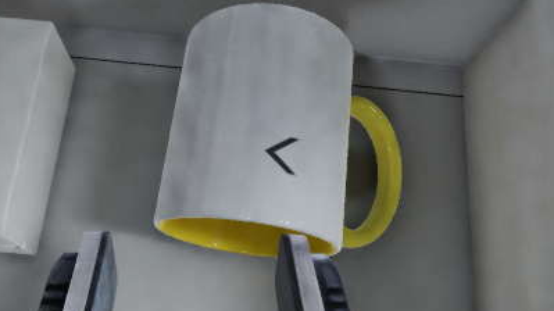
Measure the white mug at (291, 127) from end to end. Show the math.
Physical size ~ 12.0 cm
Opposite edges: (267, 256), (313, 12)
Size in the image = sqrt((313 - 267)**2 + (256 - 12)**2) = 248 px
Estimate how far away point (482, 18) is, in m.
0.254
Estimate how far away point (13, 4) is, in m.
0.289
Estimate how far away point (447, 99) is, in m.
0.290
